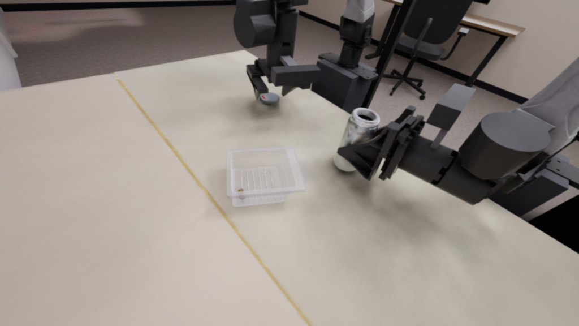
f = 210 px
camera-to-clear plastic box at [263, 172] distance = 38.8 centimeters
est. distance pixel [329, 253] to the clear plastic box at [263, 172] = 17.4 centimeters
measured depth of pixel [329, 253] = 30.3 centimeters
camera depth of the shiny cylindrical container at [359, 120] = 33.8 centimeters
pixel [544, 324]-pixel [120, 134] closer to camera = pixel [544, 324]
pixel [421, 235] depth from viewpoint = 34.3 centimeters
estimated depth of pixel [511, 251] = 34.4 centimeters
